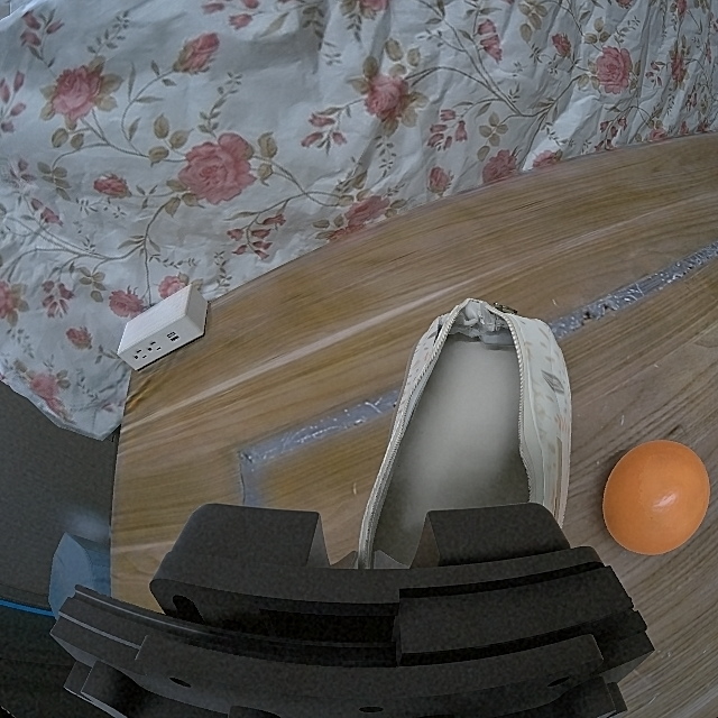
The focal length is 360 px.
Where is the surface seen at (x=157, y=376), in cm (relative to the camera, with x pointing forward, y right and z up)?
(45.1, -28.3, -2.4)

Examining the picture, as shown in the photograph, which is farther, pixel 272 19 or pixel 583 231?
pixel 583 231

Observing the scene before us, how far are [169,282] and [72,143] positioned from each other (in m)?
0.254

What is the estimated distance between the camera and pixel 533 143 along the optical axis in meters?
0.425

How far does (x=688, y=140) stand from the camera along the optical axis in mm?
388

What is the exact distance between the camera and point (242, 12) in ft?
0.671

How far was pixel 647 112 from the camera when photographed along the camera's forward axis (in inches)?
14.83

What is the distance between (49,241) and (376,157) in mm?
447

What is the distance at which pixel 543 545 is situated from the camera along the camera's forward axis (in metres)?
0.039

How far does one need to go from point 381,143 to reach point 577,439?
0.367m

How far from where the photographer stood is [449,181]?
0.445 m

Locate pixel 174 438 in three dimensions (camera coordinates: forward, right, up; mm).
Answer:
(375, -216, -92)

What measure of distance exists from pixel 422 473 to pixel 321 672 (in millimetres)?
157

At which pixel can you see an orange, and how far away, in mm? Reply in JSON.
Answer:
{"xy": [656, 496], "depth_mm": 140}

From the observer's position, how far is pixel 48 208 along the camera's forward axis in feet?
0.996

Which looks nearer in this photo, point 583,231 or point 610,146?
point 583,231

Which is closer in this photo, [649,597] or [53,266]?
[649,597]

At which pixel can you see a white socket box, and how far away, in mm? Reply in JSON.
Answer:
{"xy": [187, 303], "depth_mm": 440}

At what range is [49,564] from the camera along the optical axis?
3.118 feet
